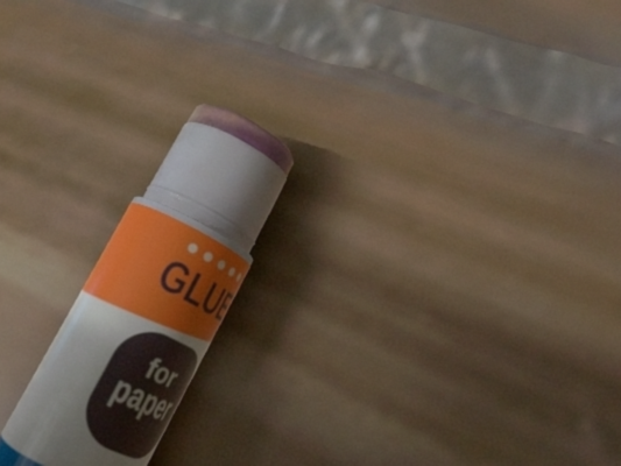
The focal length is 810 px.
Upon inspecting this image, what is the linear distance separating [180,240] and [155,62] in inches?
2.73

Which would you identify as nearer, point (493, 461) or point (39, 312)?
point (493, 461)

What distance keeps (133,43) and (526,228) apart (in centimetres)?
11.0

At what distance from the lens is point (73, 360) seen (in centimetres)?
14.9

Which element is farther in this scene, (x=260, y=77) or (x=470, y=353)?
(x=260, y=77)

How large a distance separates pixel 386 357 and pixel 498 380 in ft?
0.072

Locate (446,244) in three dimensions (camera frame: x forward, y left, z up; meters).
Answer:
(0.166, -0.028, -0.002)

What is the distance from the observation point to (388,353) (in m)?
0.162

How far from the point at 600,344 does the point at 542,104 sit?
52 millimetres

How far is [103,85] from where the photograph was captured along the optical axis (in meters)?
0.206

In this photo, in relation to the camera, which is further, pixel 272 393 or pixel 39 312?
pixel 39 312

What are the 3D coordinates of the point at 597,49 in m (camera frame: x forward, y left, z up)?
(0.171, -0.060, 0.039)

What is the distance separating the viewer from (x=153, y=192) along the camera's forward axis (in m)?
0.160

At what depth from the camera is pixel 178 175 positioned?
15.8cm

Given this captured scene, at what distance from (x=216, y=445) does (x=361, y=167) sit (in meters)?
0.066

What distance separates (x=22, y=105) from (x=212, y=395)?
0.096 m

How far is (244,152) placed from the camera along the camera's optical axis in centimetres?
15.9

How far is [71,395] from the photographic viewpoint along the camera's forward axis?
146mm

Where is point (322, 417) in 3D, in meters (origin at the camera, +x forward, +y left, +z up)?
(0.161, -0.002, -0.037)

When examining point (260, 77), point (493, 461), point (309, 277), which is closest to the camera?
point (493, 461)

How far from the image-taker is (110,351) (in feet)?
0.485

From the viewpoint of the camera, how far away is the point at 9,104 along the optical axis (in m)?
0.213

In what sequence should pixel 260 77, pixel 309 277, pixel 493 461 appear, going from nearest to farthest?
pixel 493 461, pixel 309 277, pixel 260 77
